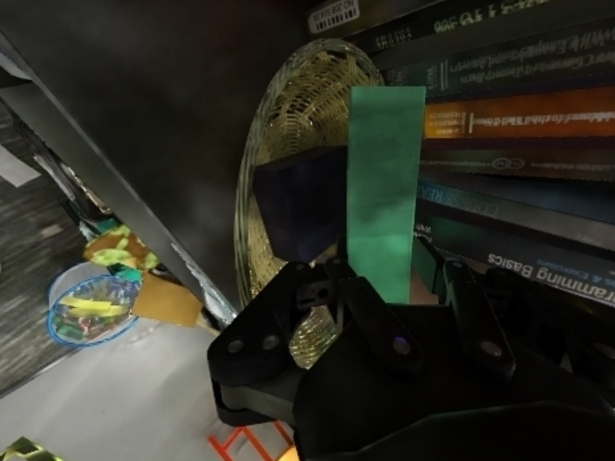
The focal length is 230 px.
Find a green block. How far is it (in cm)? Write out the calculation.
Position in the image: (376, 221)
Opposite edges: (346, 190), (415, 195)
Span in the image = √((415 − 346)² + (195 − 190)²) = 69 px
Physical span ≈ 3.7 cm
Depth = focal length × physical span / span in the image = 230 × 3.7 / 69 = 12.3 cm
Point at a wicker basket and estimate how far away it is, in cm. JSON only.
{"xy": [259, 261], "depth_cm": 18.4}
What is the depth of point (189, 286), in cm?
50.9
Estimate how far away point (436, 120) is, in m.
0.188
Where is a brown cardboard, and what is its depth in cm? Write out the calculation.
Position in the image: (170, 303)
Opposite edges: (138, 291), (200, 309)
Span in the image = √((200 − 138)² + (309 − 291)²) = 65 px
Physical span ≈ 19.1 cm
Depth = focal length × physical span / span in the image = 230 × 19.1 / 65 = 67.6 cm
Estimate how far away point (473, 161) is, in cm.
18.8
